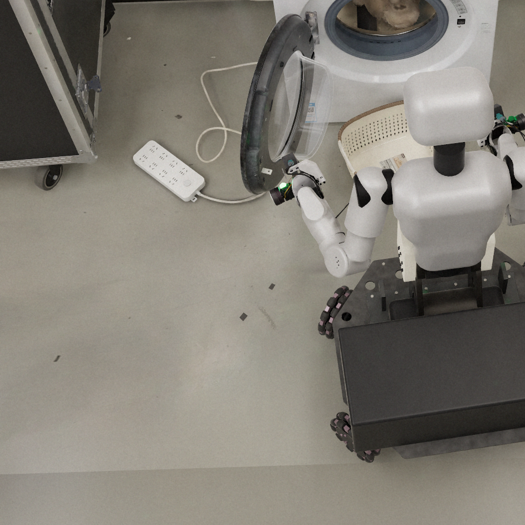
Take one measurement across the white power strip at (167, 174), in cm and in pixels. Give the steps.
Real size ≈ 9.2 cm
Edge pixels: (161, 183), (179, 159)
Apparent size = sqrt((179 - 161)^2 + (183 - 159)^2) = 30 px
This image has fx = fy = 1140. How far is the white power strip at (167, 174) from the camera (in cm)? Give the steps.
Depth = focal length * real size / apparent size = 1140 * 9.2 / 30 = 349.6 cm
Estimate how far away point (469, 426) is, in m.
2.760
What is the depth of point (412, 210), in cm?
243.5
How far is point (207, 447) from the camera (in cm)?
300.5
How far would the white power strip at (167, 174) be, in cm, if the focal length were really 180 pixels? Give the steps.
Depth = focal length * real size / apparent size = 180 * 9.2 / 30 = 55.2 cm
